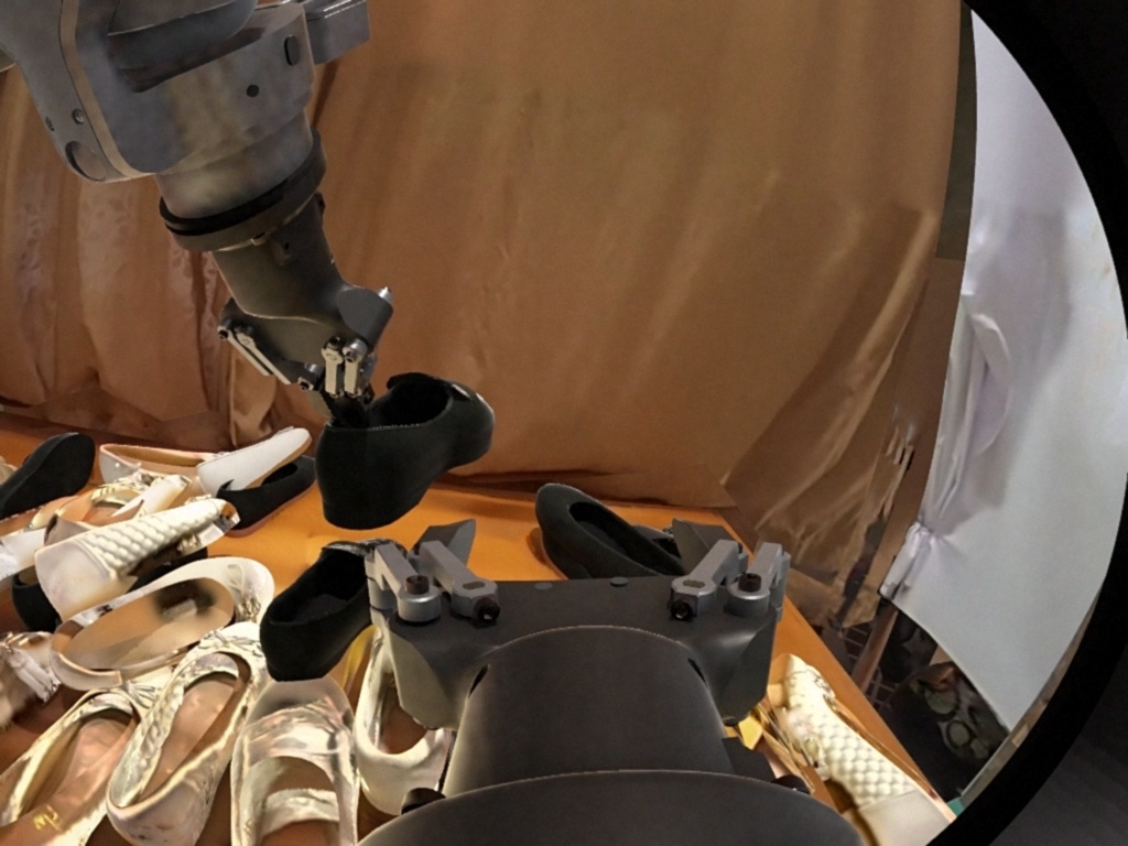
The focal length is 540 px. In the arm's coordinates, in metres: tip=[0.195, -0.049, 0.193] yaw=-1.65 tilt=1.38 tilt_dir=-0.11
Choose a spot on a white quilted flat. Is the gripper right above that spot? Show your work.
White quilted flat: pixel (119, 562)
Spot straight below the gripper: (517, 805)
Gap right in the picture ≈ -0.339 m
Gap up in the picture ≈ 0.059 m
Picture right, in the arm's axes = (cos(yaw), sin(yaw)) = (cos(-1.65), sin(-1.65)) = (-0.079, -0.997)
Picture up, in the arm's axes = (-sin(yaw), cos(yaw)) = (0.997, -0.079)
Move = gap right × picture right + gap up × picture up = -0.339 × (-0.079, -0.997) + 0.059 × (0.997, -0.079) = (0.086, 0.333) m
New position = tip + move = (0.195, -0.049) + (0.086, 0.333) = (0.281, 0.284) m
Distance to move = √(0.086² + 0.333²) = 0.344 m
Lined up (within 0.02 m)? 0.344 ≥ 0.02, so no
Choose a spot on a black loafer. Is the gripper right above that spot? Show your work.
Black loafer: pixel (452, 424)
Spot straight below the gripper: (517, 805)
Gap right in the picture ≈ -0.080 m
Gap up in the picture ≈ 0.142 m
Picture right, in the arm's axes = (cos(yaw), sin(yaw)) = (cos(-1.65), sin(-1.65)) = (-0.079, -0.997)
Picture up, in the arm's axes = (-sin(yaw), cos(yaw)) = (0.997, -0.079)
Move = gap right × picture right + gap up × picture up = -0.080 × (-0.079, -0.997) + 0.142 × (0.997, -0.079) = (0.148, 0.069) m
New position = tip + move = (0.195, -0.049) + (0.148, 0.069) = (0.343, 0.020) m
Distance to move = √(0.148² + 0.069²) = 0.163 m
Lined up (within 0.02 m)? 0.163 ≥ 0.02, so no
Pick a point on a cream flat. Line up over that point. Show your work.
Cream flat: pixel (185, 600)
Spot straight below the gripper: (517, 805)
Gap right in the picture ≈ -0.308 m
Gap up in the picture ≈ 0.102 m
Picture right, in the arm's axes = (cos(yaw), sin(yaw)) = (cos(-1.65), sin(-1.65)) = (-0.079, -0.997)
Picture up, in the arm's axes = (-sin(yaw), cos(yaw)) = (0.997, -0.079)
Move = gap right × picture right + gap up × picture up = -0.308 × (-0.079, -0.997) + 0.102 × (0.997, -0.079) = (0.126, 0.299) m
New position = tip + move = (0.195, -0.049) + (0.126, 0.299) = (0.321, 0.250) m
Distance to move = √(0.126² + 0.299²) = 0.324 m
Lined up already (within 0.02 m)? 0.324 ≥ 0.02, so no
